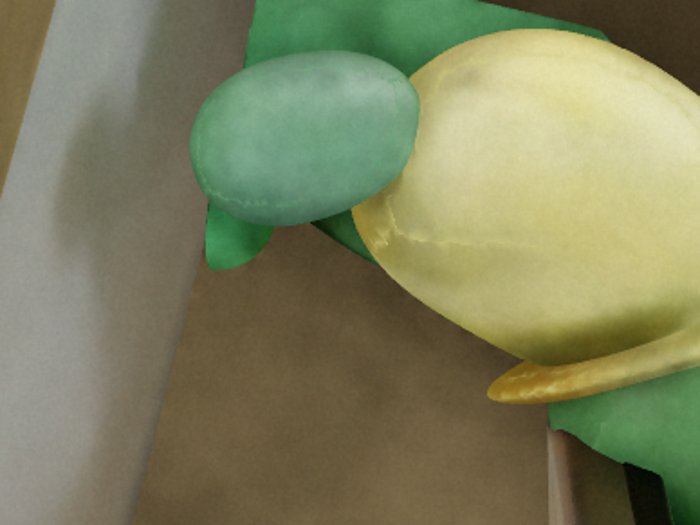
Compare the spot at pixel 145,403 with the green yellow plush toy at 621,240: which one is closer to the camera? The green yellow plush toy at 621,240
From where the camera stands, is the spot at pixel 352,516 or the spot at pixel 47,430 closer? The spot at pixel 47,430
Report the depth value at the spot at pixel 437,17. Approx. 16.2 cm
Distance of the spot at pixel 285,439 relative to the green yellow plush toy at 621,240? Approx. 7.6 cm
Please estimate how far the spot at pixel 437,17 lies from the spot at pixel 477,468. Approx. 6.6 cm
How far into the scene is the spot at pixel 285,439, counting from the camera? Approx. 21.7 cm
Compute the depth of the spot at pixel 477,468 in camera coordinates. Approx. 21.6 cm
